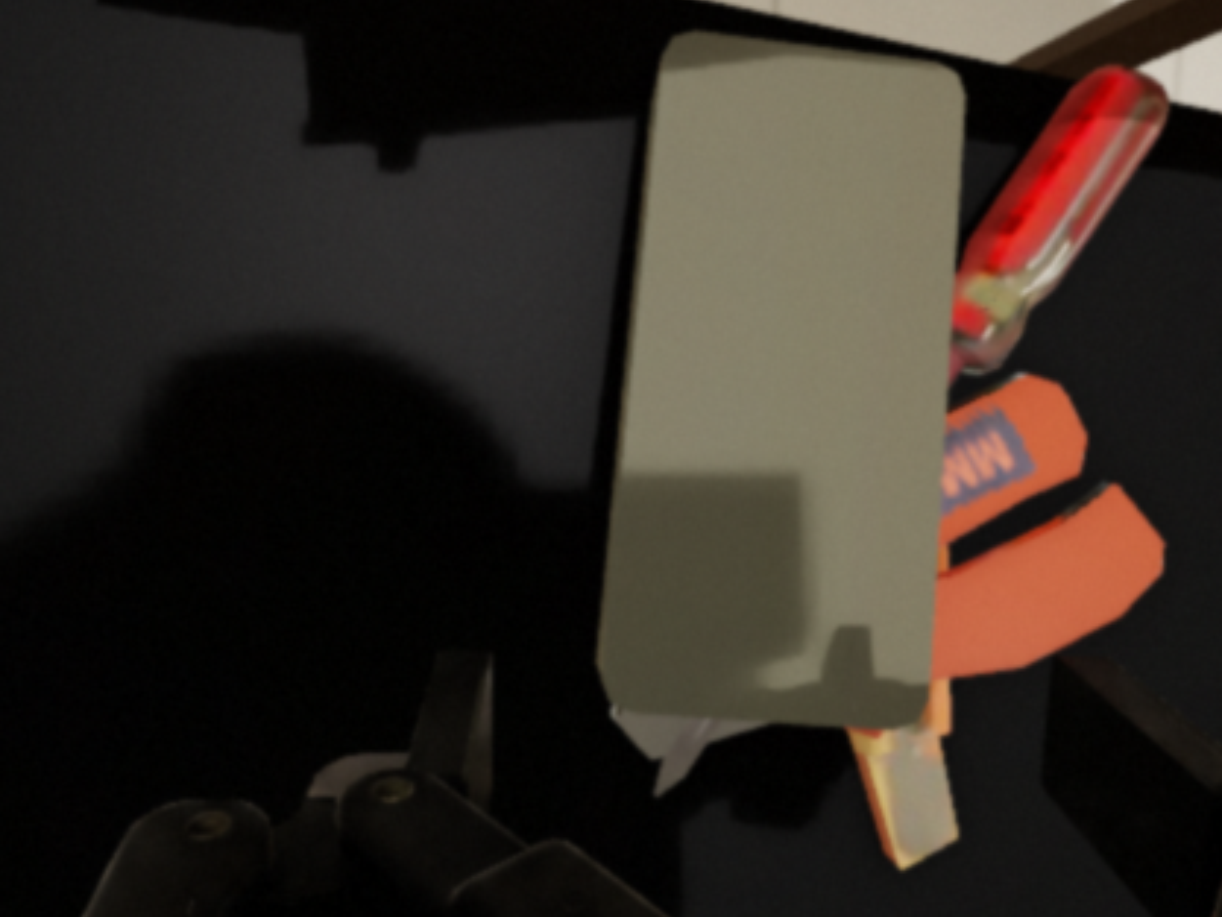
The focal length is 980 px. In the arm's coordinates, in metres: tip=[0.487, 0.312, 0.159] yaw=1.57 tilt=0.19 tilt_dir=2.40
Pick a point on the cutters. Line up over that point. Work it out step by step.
Cutters: at (904, 795)
Spot straight below the gripper: (655, 582)
Gap right in the picture ≈ 0.084 m
Gap up in the picture ≈ -0.072 m
Picture right, in the arm's axes = (cos(yaw), sin(yaw)) = (cos(1.57), sin(1.57)) = (0.001, 1.000)
Picture up, in the arm's axes = (-sin(yaw), cos(yaw)) = (-1.000, 0.001)
Move = gap right * picture right + gap up * picture up = 0.084 * (0.001, 1.000) + (-0.072) * (-1.000, 0.001) = (0.072, 0.084) m
New position = tip + move = (0.487, 0.312) + (0.072, 0.084) = (0.559, 0.396) m
Distance to move = sqrt(0.072^2 + 0.084^2) = 0.111 m
Lined up before moving (within 0.02 m)? 0.111 >= 0.02, so no
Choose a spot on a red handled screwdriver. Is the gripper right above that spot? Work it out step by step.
Red handled screwdriver: at (1103, 159)
Spot straight below the gripper: (655, 582)
Gap right in the picture ≈ 0.128 m
Gap up in the picture ≈ 0.108 m
Picture right, in the arm's axes = (cos(yaw), sin(yaw)) = (cos(1.57), sin(1.57)) = (0.001, 1.000)
Picture up, in the arm's axes = (-sin(yaw), cos(yaw)) = (-1.000, 0.001)
Move = gap right * picture right + gap up * picture up = 0.128 * (0.001, 1.000) + 0.108 * (-1.000, 0.001) = (-0.108, 0.128) m
New position = tip + move = (0.487, 0.312) + (-0.108, 0.128) = (0.379, 0.440) m
Distance to move = sqrt((-0.108)^2 + 0.128^2) = 0.167 m
Lined up (within 0.02 m)? 0.167 >= 0.02, so no
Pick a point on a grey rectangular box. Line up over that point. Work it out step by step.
Grey rectangular box: at (836, 514)
Spot straight below the gripper: (655, 582)
Gap right in the picture ≈ 0.044 m
Gap up in the picture ≈ 0.017 m
Picture right, in the arm's axes = (cos(yaw), sin(yaw)) = (cos(1.57), sin(1.57)) = (0.001, 1.000)
Picture up, in the arm's axes = (-sin(yaw), cos(yaw)) = (-1.000, 0.001)
Move = gap right * picture right + gap up * picture up = 0.044 * (0.001, 1.000) + 0.017 * (-1.000, 0.001) = (-0.017, 0.044) m
New position = tip + move = (0.487, 0.312) + (-0.017, 0.044) = (0.470, 0.356) m
Distance to move = sqrt((-0.017)^2 + 0.044^2) = 0.047 m
Lined up before moving (within 0.02 m)? 0.047 >= 0.02, so no
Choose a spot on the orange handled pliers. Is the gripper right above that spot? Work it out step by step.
Orange handled pliers: at (1027, 604)
Spot straight below the gripper: (655, 582)
Gap right in the picture ≈ 0.112 m
Gap up in the picture ≈ -0.014 m
Picture right, in the arm's axes = (cos(yaw), sin(yaw)) = (cos(1.57), sin(1.57)) = (0.001, 1.000)
Picture up, in the arm's axes = (-sin(yaw), cos(yaw)) = (-1.000, 0.001)
Move = gap right * picture right + gap up * picture up = 0.112 * (0.001, 1.000) + (-0.014) * (-1.000, 0.001) = (0.014, 0.112) m
New position = tip + move = (0.487, 0.312) + (0.014, 0.112) = (0.501, 0.424) m
Distance to move = sqrt(0.014^2 + 0.112^2) = 0.113 m
Lined up (within 0.02 m)? 0.113 >= 0.02, so no
